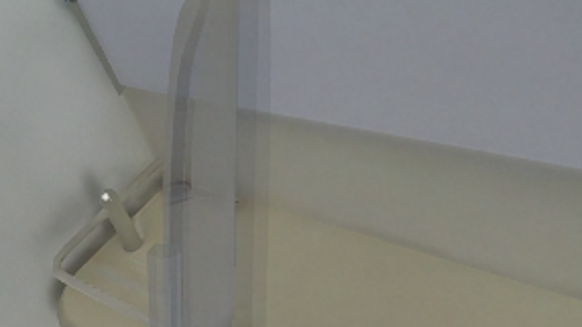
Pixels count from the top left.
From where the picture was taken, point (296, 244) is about 33.8 cm away.
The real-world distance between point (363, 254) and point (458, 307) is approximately 4.8 cm.
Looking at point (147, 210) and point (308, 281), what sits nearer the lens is point (308, 281).
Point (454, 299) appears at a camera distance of 29.3 cm.
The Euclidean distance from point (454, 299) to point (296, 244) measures 7.4 cm.
